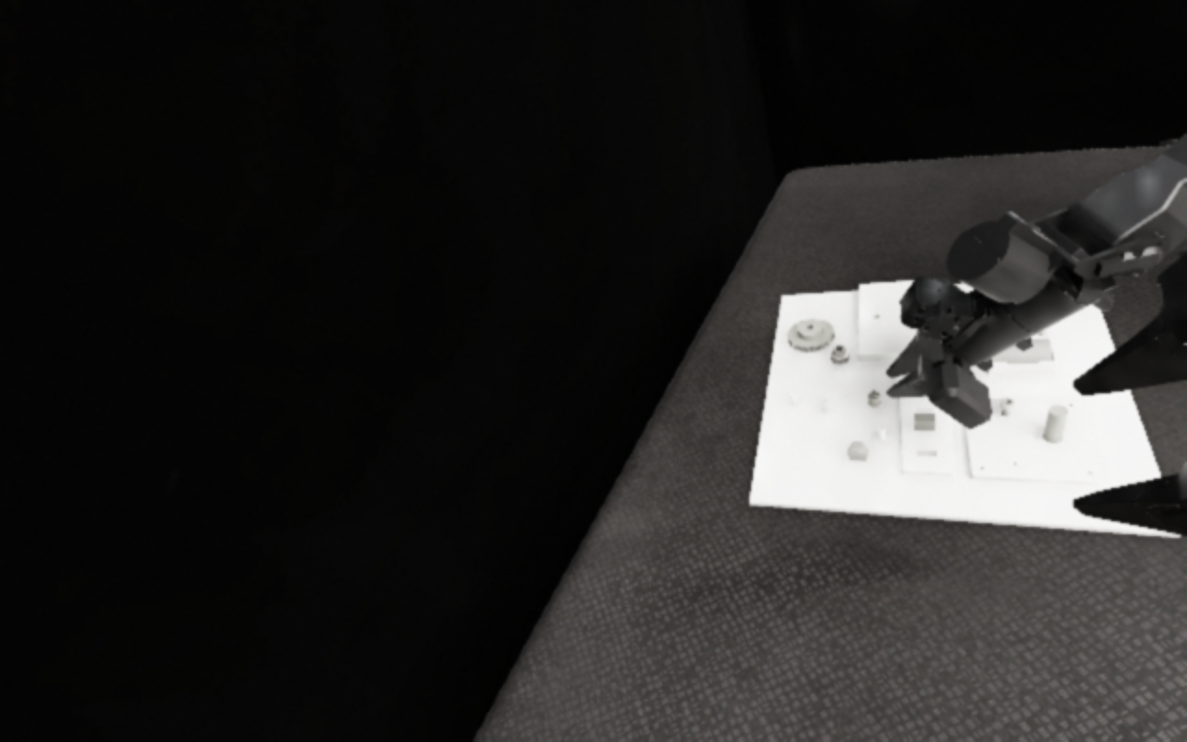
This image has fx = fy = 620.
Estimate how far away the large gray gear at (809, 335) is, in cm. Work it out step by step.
True size: about 6.4 cm
Edge pixels: (786, 335), (834, 335)
Size in the image = 834 - 786 = 48 px
Distance from the camera = focal length * true size / size in the image = 620 * 6.4 / 48 = 82.7 cm
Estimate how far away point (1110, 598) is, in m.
0.541
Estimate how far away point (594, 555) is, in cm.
74.0
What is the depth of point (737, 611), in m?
0.638
